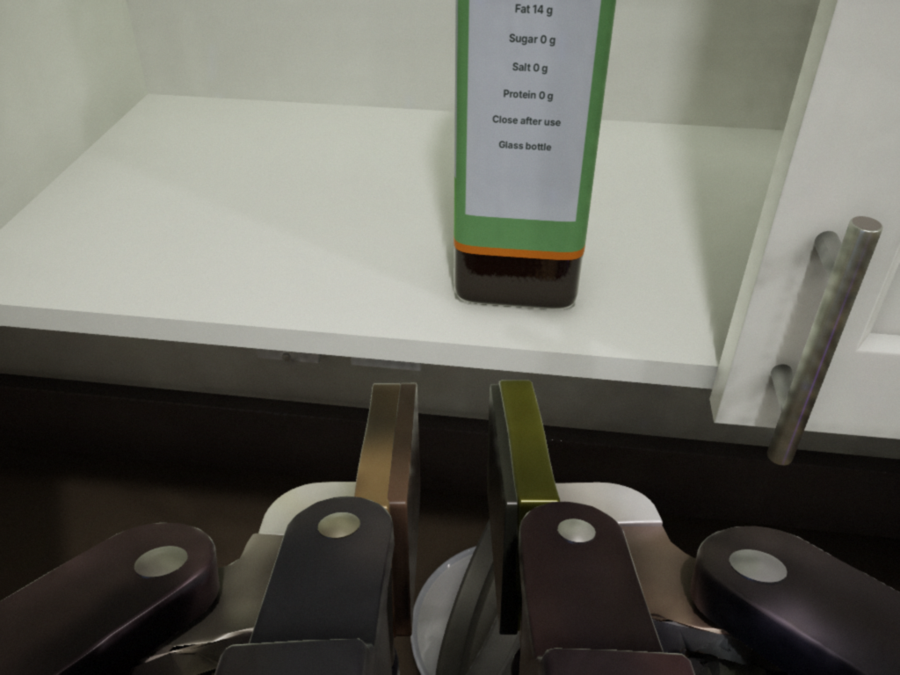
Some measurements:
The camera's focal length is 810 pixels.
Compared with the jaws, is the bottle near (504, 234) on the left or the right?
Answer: right
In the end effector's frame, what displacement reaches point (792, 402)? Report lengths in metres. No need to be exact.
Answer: 0.15 m to the right; 0.10 m down; 0.20 m forward
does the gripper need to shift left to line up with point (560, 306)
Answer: no
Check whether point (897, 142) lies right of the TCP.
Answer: yes
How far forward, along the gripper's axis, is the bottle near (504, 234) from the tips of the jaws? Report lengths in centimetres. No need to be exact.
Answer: 30 cm
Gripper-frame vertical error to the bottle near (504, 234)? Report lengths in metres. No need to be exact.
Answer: 0.05 m down
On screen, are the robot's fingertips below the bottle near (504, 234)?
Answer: yes
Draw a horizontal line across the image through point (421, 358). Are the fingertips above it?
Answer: no
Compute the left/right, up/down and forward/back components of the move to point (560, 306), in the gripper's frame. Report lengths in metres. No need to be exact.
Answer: 0.06 m to the right; 0.09 m down; 0.31 m forward
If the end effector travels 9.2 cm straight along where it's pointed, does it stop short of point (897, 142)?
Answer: yes
